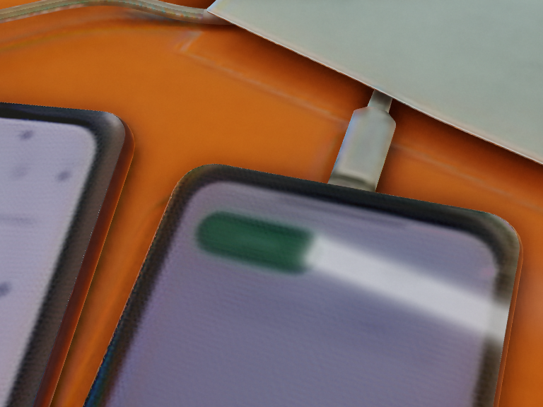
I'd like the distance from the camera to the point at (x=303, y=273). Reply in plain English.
I'd estimate 168 millimetres.
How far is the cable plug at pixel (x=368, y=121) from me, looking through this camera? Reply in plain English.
Estimated at 189 millimetres.
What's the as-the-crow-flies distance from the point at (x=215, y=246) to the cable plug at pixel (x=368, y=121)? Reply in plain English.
49 millimetres
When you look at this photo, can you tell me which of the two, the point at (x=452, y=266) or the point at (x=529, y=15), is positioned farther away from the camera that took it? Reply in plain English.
The point at (x=529, y=15) is further.
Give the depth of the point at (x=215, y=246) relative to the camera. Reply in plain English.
I'd say 174 millimetres.
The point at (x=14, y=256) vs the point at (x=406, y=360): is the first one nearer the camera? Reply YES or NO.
NO.
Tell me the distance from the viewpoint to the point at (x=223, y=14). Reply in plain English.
It's 208 millimetres away.
